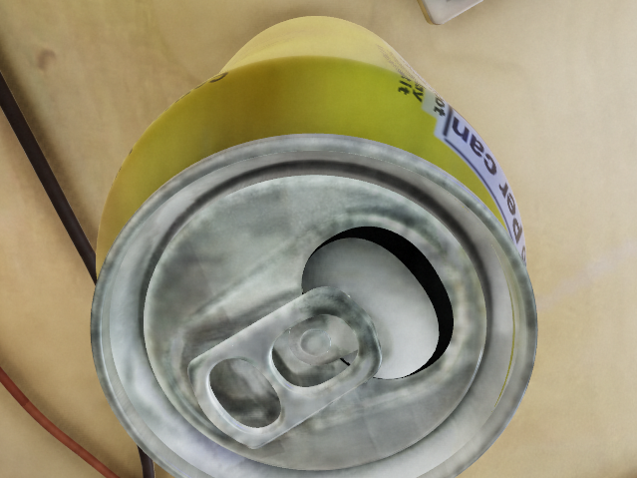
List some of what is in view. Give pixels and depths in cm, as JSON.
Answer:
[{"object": "yellow green drink can", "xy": [311, 242], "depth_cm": 6.8}, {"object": "black cable", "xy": [10, 114], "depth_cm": 17.5}, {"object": "red mouse cable", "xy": [65, 438], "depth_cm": 22.7}]

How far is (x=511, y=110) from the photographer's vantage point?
0.181m

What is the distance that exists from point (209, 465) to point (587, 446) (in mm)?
206

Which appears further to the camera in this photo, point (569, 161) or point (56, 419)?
point (56, 419)

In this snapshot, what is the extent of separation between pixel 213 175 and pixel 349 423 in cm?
3.8

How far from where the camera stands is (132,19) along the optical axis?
6.82 inches

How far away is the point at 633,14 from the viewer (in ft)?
0.558

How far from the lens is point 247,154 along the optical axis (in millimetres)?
60

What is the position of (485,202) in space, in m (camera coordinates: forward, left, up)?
(0.072, -0.021, 0.005)

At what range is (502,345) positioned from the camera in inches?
2.88

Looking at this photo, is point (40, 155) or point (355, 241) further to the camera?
point (40, 155)

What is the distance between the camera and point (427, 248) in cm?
6.8

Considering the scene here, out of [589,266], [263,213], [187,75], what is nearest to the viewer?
[263,213]

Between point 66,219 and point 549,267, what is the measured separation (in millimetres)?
166

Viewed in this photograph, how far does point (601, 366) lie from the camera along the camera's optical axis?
0.218m

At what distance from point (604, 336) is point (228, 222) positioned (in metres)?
0.192

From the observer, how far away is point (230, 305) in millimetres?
71

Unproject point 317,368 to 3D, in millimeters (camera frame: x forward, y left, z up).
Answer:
(75, 0, -17)
